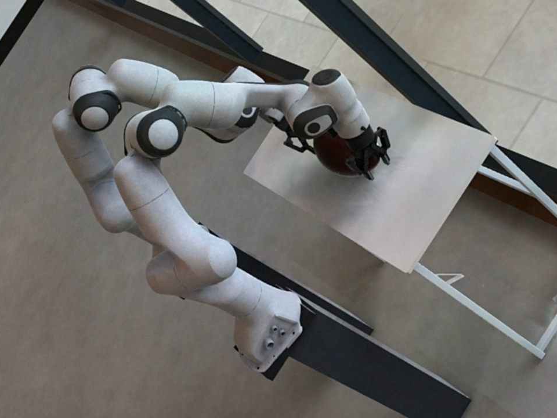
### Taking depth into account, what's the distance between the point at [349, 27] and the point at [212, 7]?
Estimated: 1.60 m.

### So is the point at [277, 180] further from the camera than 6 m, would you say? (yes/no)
no

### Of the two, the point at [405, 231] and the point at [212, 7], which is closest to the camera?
The point at [405, 231] is nearer.

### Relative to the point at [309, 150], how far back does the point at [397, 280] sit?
Depth difference is 0.66 m.

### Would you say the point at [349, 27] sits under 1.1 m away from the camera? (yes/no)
no

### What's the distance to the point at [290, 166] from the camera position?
I'd say 2.77 m.

